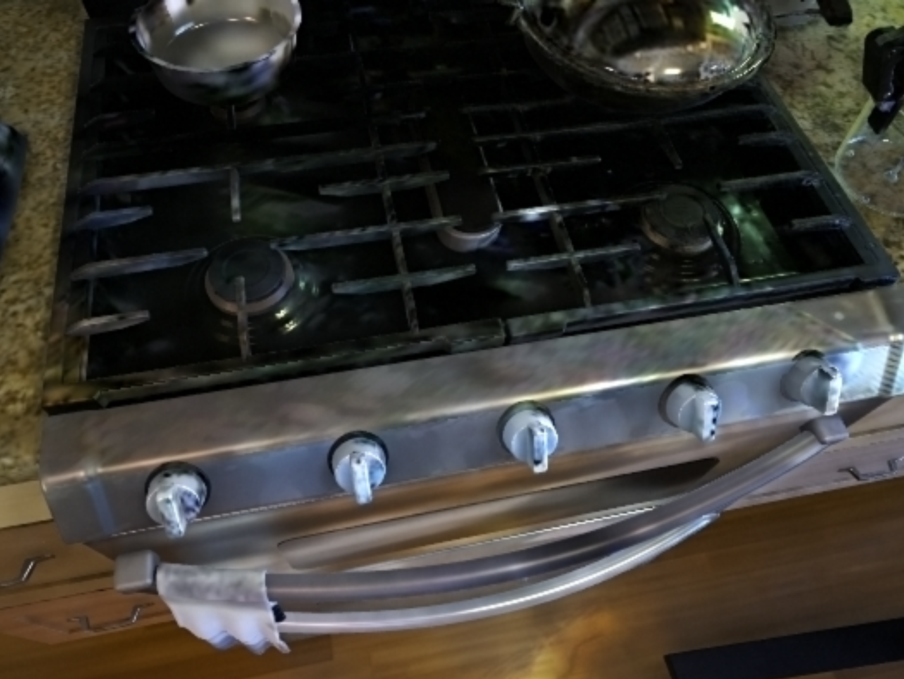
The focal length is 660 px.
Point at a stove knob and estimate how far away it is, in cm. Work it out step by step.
Position in the image: (808, 388)
Endpoints: (805, 404), (828, 361)
Size in pixels = √((828 − 805)² + (404 − 361)²) = 49 px
Actual size ≈ 4.1 cm
Depth = focal length × actual size ÷ size in pixels = 660 × 4.1 ÷ 49 = 55.2 cm
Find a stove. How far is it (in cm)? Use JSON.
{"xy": [69, 336], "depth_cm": 54.6}
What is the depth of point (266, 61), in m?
0.639
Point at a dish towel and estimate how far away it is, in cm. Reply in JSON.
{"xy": [245, 605], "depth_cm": 55.9}
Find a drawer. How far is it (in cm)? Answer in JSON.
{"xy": [126, 609], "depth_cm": 107.7}
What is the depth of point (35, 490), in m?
0.595
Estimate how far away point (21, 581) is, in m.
0.735
